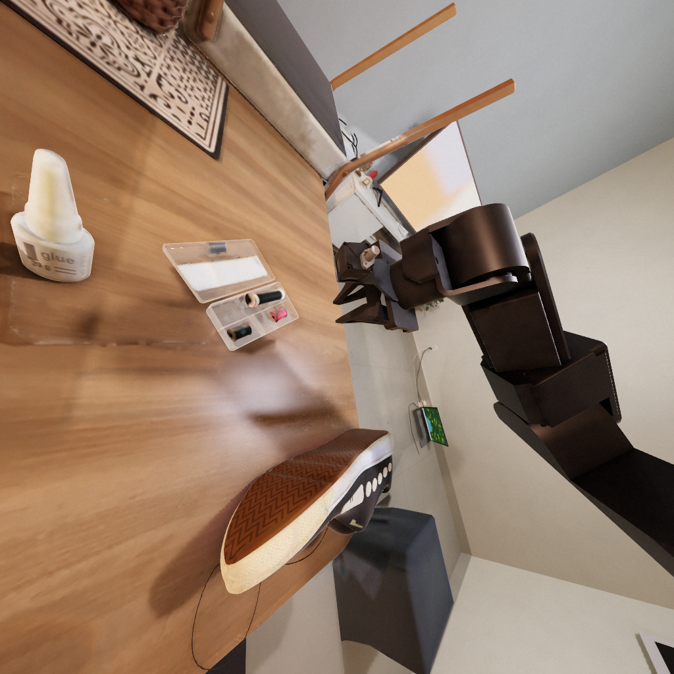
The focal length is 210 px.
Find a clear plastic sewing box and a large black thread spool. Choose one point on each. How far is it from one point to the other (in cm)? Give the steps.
Clear plastic sewing box: pixel (232, 270), depth: about 30.0 cm
Large black thread spool: pixel (274, 294), depth: about 33.0 cm
Offset in the image plane: about 5.8 cm
Depth offset = 33.0 - 30.0 = 3.0 cm
Distance = sqrt(offset in the image plane^2 + depth offset^2) = sqrt(5.8^2 + 3.0^2) = 6.5 cm
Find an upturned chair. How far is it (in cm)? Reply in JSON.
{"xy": [246, 60], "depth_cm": 42.4}
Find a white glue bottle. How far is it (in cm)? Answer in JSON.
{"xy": [33, 245], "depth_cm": 14.6}
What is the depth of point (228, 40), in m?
0.400
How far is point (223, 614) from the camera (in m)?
0.191
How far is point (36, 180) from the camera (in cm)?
11.6
